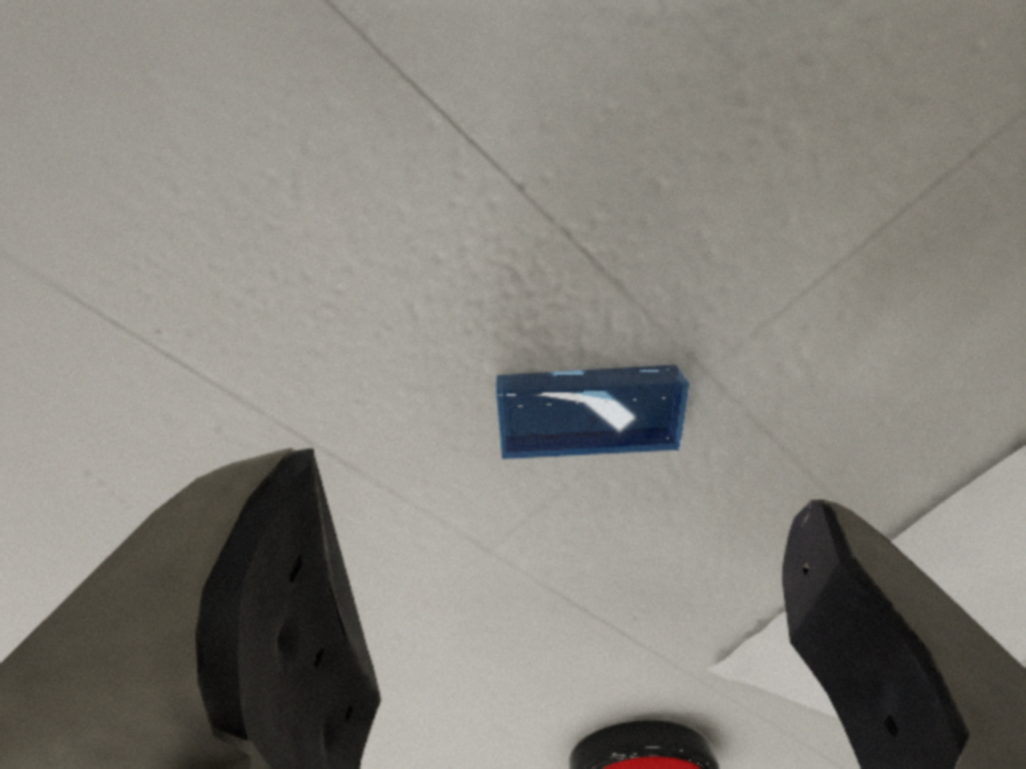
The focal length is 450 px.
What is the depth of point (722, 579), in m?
0.159
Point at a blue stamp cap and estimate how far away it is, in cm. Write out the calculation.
Location: (643, 396)
Endpoints: (497, 417), (685, 406)
Size in pixels = sqrt((685 - 497)**2 + (417 - 406)**2) = 188 px
Physical size ~ 4.8 cm
Depth = focal length * physical size / size in pixels = 450 * 4.8 / 188 = 11.5 cm
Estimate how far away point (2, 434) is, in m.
0.129
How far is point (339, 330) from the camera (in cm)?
11.4
